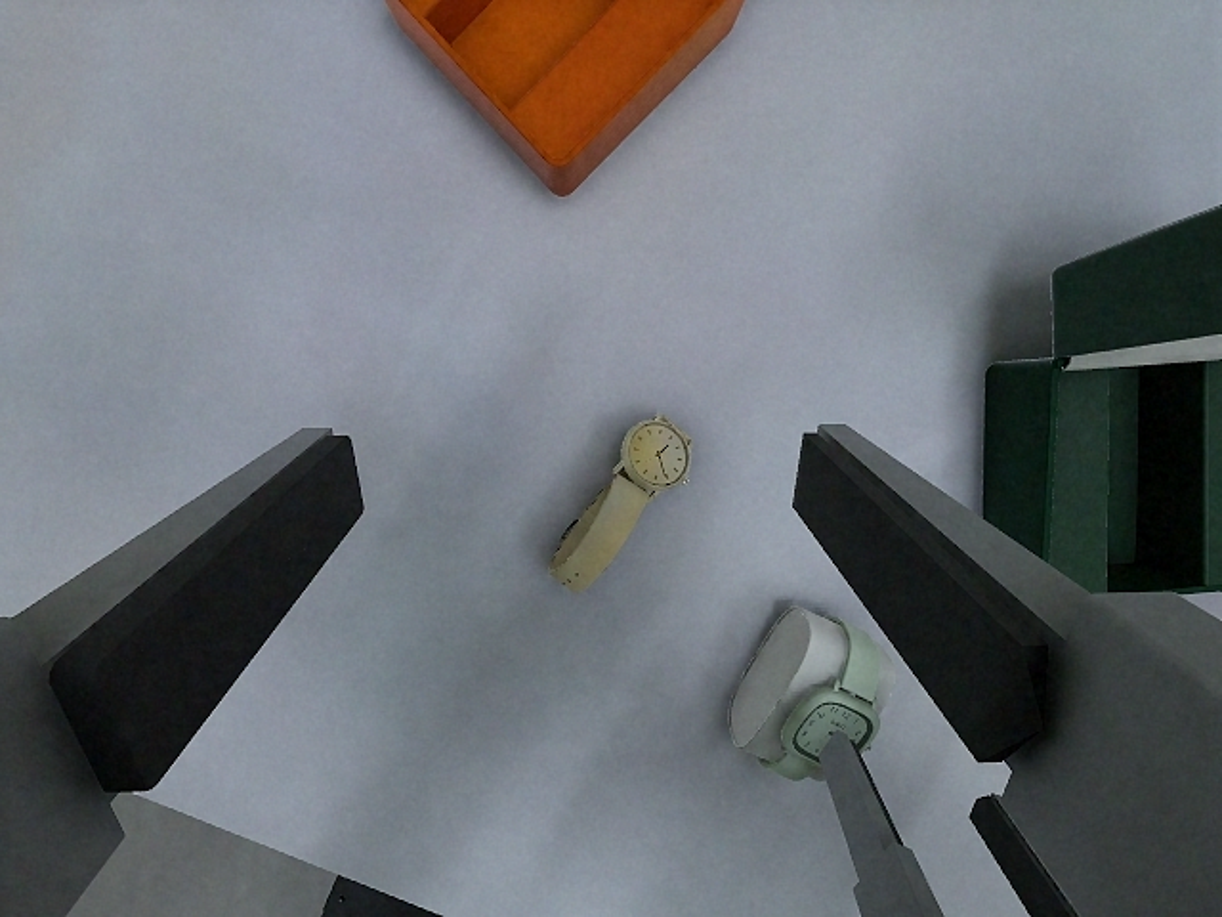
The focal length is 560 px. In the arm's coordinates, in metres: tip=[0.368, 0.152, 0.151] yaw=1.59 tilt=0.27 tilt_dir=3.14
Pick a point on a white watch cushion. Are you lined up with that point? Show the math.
White watch cushion: pixel (755, 707)
Spot straight below the gripper: (581, 411)
Offset right in the image ≈ 0.079 m
Offset up in the image ≈ -0.135 m
Image right, in the arm's axes = (cos(yaw), sin(yaw)) = (cos(1.59), sin(1.59)) = (-0.019, 1.000)
Image up, in the arm's axes = (-sin(yaw), cos(yaw)) = (-1.000, -0.019)
Move = offset right × image right + offset up × image up = 0.079 × (-0.019, 1.000) + (-0.135) × (-1.000, -0.019) = (0.133, 0.082) m
New position = tip + move = (0.368, 0.152) + (0.133, 0.082) = (0.501, 0.234) m
Length of the move = √(0.133² + 0.082²) = 0.156 m
Lined up (within 0.02 m)? 0.156 ≥ 0.02, so no
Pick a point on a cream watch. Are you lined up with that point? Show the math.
Cream watch: pixel (619, 511)
Spot straight below the gripper: (581, 411)
Offset right in the image ≈ 0.015 m
Offset up in the image ≈ -0.039 m
Image right, in the arm's axes = (cos(yaw), sin(yaw)) = (cos(1.59), sin(1.59)) = (-0.019, 1.000)
Image up, in the arm's axes = (-sin(yaw), cos(yaw)) = (-1.000, -0.019)
Move = offset right × image right + offset up × image up = 0.015 × (-0.019, 1.000) + (-0.039) × (-1.000, -0.019) = (0.039, 0.016) m
New position = tip + move = (0.368, 0.152) + (0.039, 0.016) = (0.407, 0.168) m
Length of the move = √(0.039² + 0.016²) = 0.042 m
Lined up (within 0.02 m)? 0.042 ≥ 0.02, so no
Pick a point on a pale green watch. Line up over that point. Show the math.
Pale green watch: pixel (858, 717)
Spot straight below the gripper: (581, 411)
Offset right in the image ≈ 0.114 m
Offset up in the image ≈ -0.123 m
Image right, in the arm's axes = (cos(yaw), sin(yaw)) = (cos(1.59), sin(1.59)) = (-0.019, 1.000)
Image up, in the arm's axes = (-sin(yaw), cos(yaw)) = (-1.000, -0.019)
Move = offset right × image right + offset up × image up = 0.114 × (-0.019, 1.000) + (-0.123) × (-1.000, -0.019) = (0.121, 0.116) m
New position = tip + move = (0.368, 0.152) + (0.121, 0.116) = (0.489, 0.268) m
Length of the move = √(0.121² + 0.116²) = 0.168 m
Lined up to begin with (within 0.02 m)? 0.168 ≥ 0.02, so no
